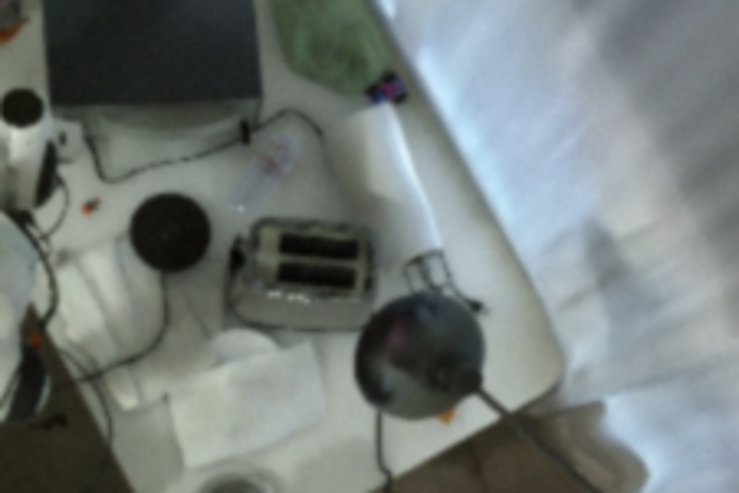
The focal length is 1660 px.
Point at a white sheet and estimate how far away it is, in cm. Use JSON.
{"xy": [280, 396], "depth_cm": 288.4}
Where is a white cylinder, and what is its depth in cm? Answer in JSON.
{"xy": [376, 172], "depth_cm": 289.1}
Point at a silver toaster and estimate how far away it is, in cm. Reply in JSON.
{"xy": [267, 281], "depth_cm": 274.9}
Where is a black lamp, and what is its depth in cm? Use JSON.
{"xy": [418, 373], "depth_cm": 231.9}
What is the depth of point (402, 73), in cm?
304.0
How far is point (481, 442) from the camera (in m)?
3.699
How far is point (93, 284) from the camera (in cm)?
286.8
